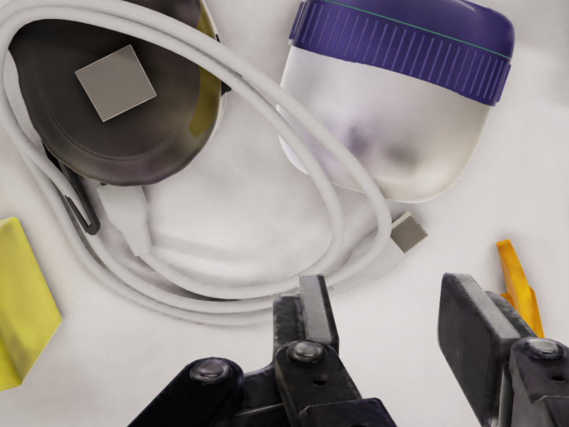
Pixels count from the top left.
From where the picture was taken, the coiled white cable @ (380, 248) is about 22.1 cm away.
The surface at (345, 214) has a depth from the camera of 25.2 cm.
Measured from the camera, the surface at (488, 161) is 24.7 cm away.
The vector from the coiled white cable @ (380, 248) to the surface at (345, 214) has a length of 3.4 cm.
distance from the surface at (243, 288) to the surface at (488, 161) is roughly 11.0 cm
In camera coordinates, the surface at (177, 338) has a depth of 26.7 cm.
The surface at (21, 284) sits 23.4 cm from the camera.
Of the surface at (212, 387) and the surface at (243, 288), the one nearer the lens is the surface at (212, 387).
